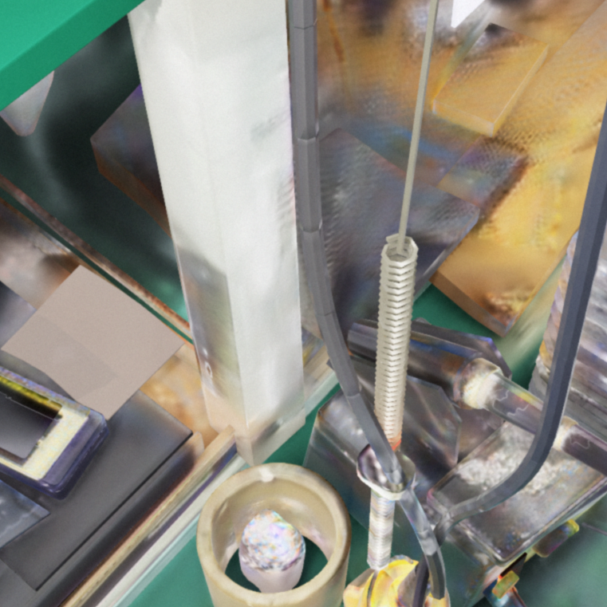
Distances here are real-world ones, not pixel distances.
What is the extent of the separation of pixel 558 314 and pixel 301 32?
0.522 meters

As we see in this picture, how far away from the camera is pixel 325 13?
103.6 cm

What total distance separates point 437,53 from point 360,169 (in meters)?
0.164

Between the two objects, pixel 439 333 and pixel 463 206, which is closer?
pixel 439 333

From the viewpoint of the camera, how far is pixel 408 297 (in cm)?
33.2

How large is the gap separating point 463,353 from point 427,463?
0.285ft

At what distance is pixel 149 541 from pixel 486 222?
0.357m

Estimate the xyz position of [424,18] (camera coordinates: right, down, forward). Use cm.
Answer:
(10.6, -25.0, 103.9)

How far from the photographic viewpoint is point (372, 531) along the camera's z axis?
1.561ft

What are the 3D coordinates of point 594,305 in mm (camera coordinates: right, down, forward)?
(177, 1, 719)

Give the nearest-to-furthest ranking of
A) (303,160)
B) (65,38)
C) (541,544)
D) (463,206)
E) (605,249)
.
(303,160), (65,38), (605,249), (541,544), (463,206)

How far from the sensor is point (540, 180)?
37.23 inches

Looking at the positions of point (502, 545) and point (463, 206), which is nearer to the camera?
point (502, 545)

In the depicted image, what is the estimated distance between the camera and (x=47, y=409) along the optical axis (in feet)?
2.534

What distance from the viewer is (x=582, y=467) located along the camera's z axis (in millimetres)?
722

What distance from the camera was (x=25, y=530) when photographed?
74.6 centimetres

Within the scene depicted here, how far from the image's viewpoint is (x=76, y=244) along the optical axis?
0.898 metres
